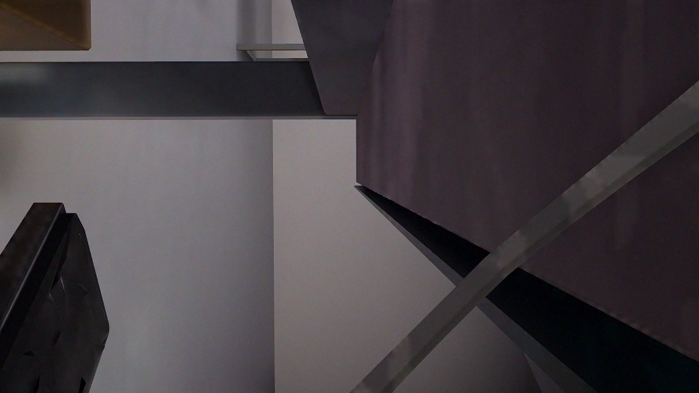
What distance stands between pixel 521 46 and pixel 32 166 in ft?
6.062

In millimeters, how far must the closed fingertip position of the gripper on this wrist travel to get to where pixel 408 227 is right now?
66

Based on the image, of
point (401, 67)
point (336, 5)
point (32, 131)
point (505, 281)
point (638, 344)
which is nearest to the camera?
point (638, 344)

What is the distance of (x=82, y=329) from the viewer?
0.337 ft

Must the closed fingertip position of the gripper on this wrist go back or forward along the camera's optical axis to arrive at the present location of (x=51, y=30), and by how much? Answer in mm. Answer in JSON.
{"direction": "forward", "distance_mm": 514}

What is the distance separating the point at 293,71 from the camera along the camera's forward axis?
0.726 metres

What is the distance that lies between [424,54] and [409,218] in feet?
0.229

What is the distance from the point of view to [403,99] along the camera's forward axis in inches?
7.69

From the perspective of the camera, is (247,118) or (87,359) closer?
(87,359)

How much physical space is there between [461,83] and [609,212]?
0.191 ft

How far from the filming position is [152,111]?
0.726 meters

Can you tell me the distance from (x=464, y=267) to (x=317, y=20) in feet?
0.580

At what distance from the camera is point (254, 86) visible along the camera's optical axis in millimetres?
726

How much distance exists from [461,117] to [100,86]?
681 mm

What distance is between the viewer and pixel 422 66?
151mm

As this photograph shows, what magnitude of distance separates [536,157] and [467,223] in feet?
0.117

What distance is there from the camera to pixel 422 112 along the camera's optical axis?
151mm

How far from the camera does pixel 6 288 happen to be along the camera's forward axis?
0.290 ft

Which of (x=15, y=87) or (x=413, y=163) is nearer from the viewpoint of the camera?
(x=413, y=163)

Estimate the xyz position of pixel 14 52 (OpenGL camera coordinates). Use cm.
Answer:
(-74.7, 32.2, -165.7)

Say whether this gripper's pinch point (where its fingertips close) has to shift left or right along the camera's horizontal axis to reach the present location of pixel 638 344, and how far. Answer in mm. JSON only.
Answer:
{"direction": "right", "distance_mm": 16}

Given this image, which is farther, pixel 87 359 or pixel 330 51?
pixel 330 51

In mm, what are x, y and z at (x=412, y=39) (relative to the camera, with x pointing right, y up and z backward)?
(14, 36, -171)

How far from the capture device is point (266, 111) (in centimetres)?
72.7

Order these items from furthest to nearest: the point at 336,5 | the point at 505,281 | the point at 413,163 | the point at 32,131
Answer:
the point at 32,131
the point at 336,5
the point at 413,163
the point at 505,281

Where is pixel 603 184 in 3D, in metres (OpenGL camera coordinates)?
(0.006, 0.000, -0.017)

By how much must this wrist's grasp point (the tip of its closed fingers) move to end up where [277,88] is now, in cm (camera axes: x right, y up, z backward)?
(-7.5, 11.7, -61.8)
